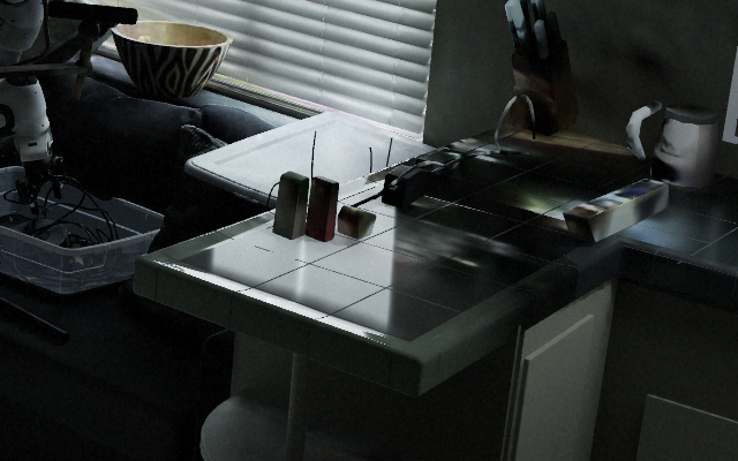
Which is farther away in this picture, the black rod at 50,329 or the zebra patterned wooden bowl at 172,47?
The zebra patterned wooden bowl

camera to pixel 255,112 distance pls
14.2 feet

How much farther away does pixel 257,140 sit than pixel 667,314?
2.8 feet

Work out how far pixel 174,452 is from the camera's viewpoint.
11.1 feet

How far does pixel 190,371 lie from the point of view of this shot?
11.8 feet

